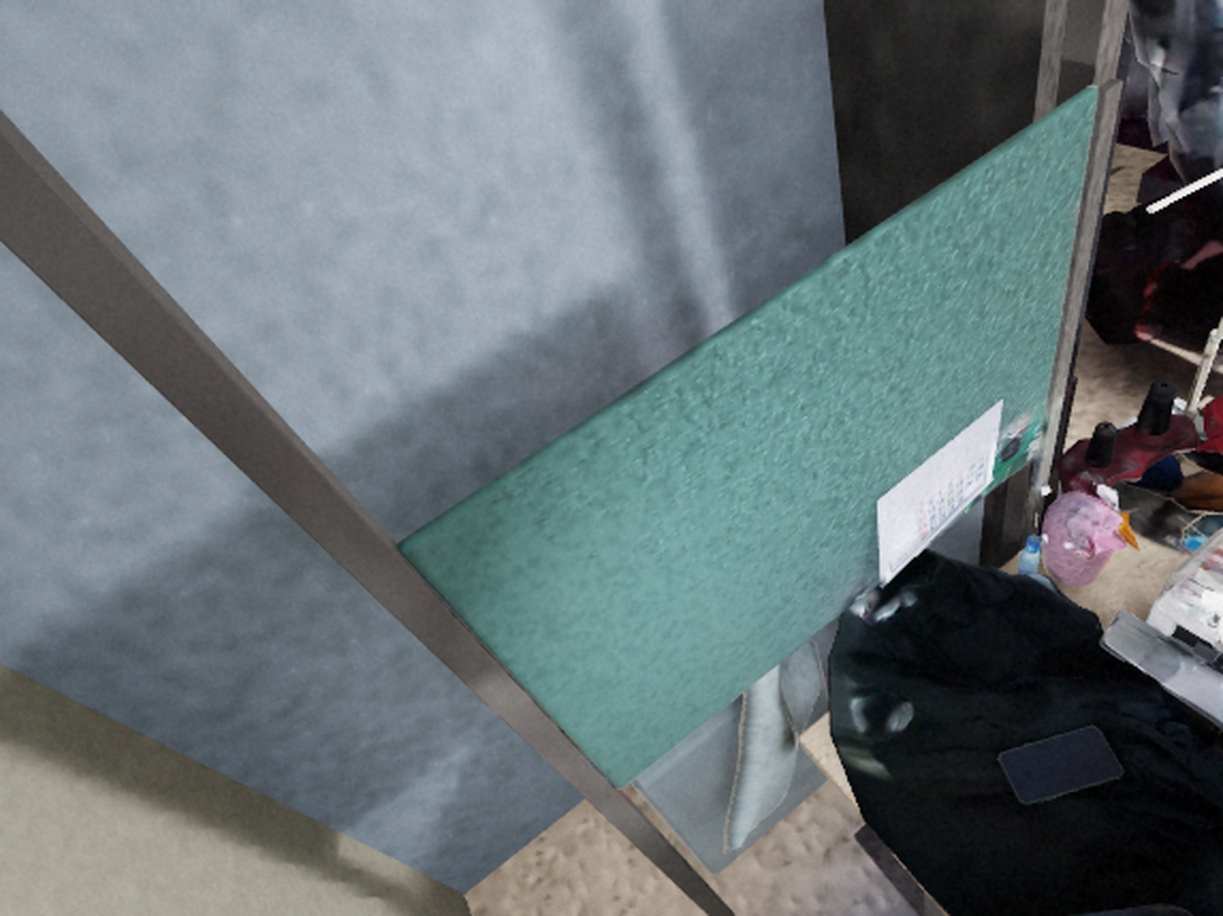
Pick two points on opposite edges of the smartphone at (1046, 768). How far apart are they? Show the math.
True size ~ 16.2 cm
Endpoints: (1007, 781), (1111, 749)
Apparent size = sqrt((1111 - 1007)**2 + (781 - 749)**2) = 109 px
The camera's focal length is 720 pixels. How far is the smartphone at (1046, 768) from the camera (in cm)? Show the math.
Depth = focal length * true size / apparent size = 720 * 16.2 / 109 = 107.0 cm
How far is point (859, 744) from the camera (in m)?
1.233
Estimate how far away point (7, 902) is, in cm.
81.1
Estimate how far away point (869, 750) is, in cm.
122.1
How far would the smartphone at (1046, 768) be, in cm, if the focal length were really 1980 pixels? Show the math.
Depth = focal length * true size / apparent size = 1980 * 16.2 / 109 = 294.3 cm
